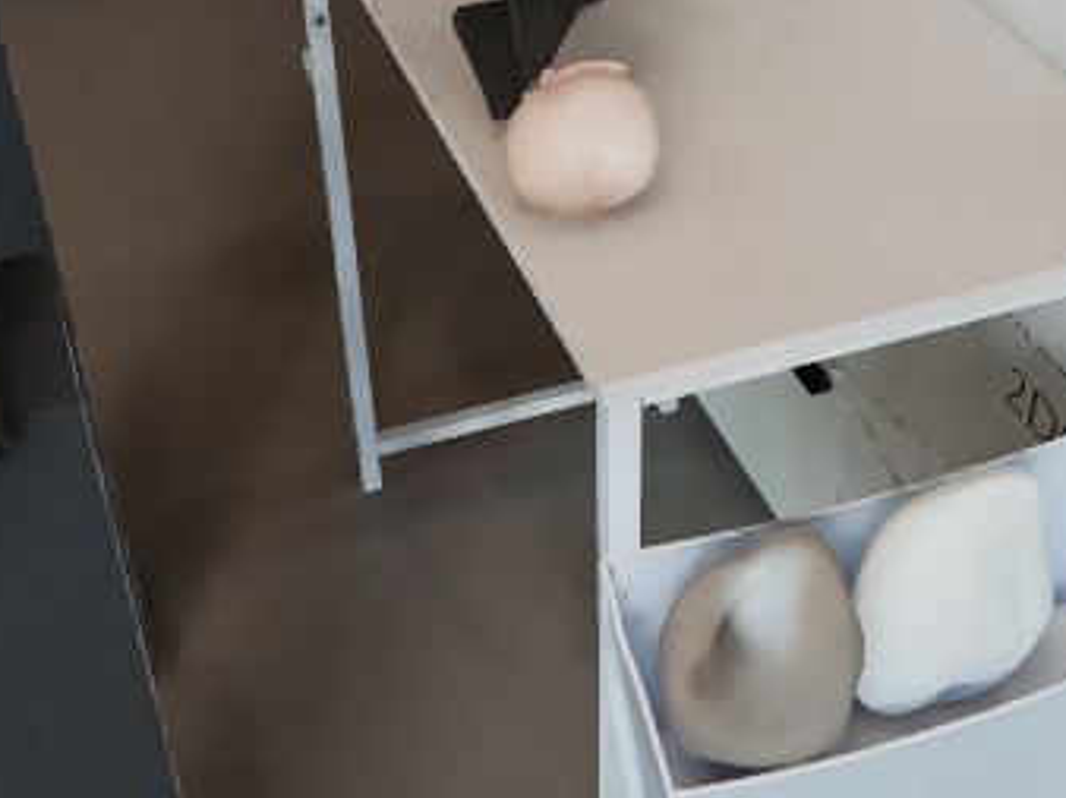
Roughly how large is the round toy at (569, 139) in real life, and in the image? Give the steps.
True span: about 8.8 cm
Opposite edges: (504, 152), (658, 122)
Span in pixels = sqrt((658 - 504)^2 + (152 - 122)^2) = 157 px
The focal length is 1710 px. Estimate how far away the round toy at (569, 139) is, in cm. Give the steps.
Distance = focal length * true span / span in pixels = 1710 * 8.8 / 157 = 95.8 cm
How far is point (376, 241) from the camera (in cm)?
229.0
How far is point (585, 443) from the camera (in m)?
1.968
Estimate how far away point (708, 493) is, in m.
1.902
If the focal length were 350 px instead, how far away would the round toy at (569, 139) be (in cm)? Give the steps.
Distance = focal length * true span / span in pixels = 350 * 8.8 / 157 = 19.6 cm
